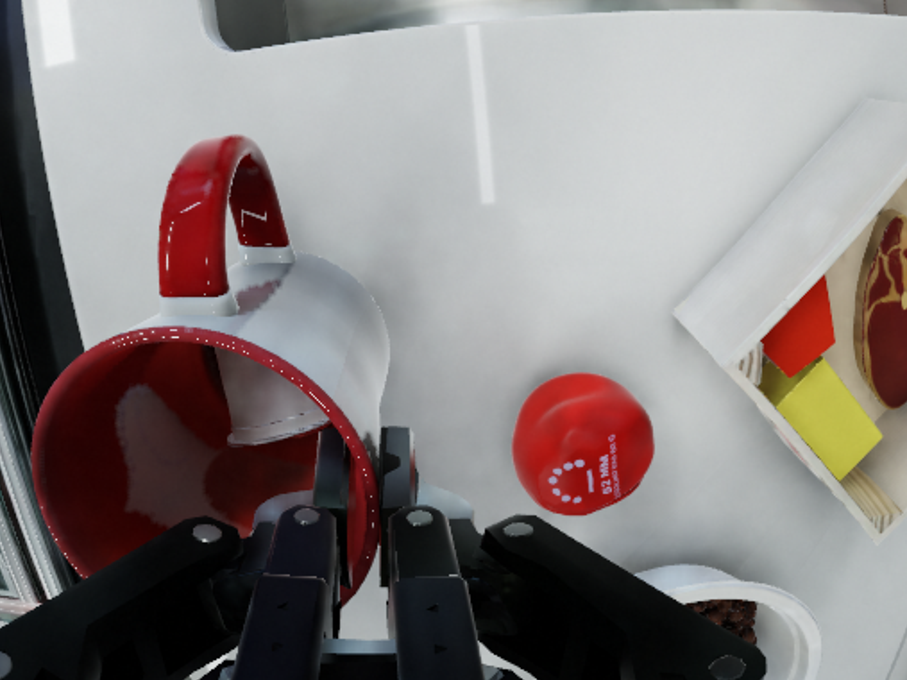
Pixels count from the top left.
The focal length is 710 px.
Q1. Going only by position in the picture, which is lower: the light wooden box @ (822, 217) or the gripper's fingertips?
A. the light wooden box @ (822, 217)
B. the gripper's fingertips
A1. B

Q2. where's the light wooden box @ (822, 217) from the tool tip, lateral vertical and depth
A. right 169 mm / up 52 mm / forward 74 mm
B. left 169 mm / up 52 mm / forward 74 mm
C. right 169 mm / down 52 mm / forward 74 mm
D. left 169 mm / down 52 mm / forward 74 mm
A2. A

